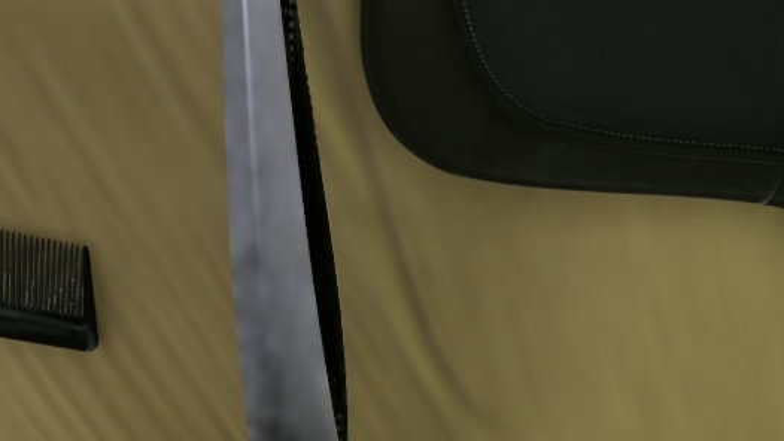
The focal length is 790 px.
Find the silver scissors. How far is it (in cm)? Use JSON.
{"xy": [270, 121], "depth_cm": 6.8}
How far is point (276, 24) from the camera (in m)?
0.064
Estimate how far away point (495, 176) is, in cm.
14.3
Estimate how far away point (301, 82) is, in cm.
6.7
